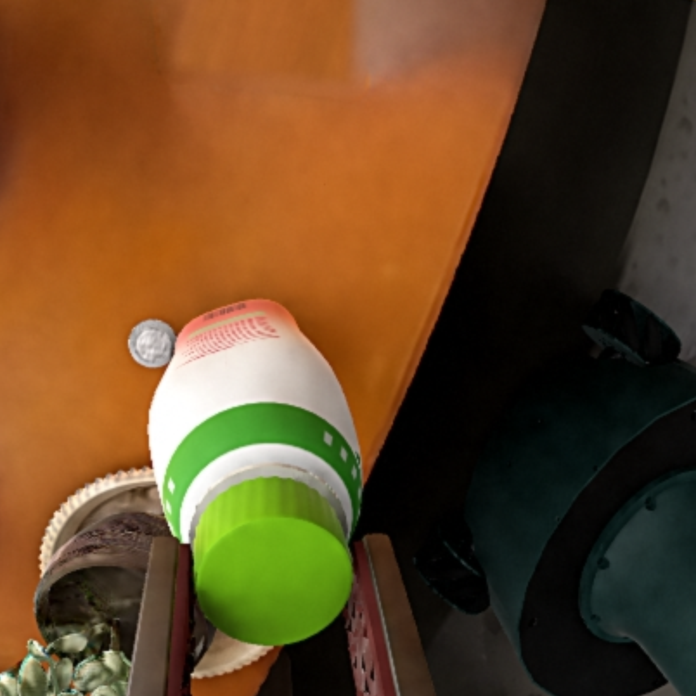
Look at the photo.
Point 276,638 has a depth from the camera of 10.2 cm.
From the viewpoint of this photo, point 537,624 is 61.1 cm away.
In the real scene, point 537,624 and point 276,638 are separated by 62.4 cm, point to point.
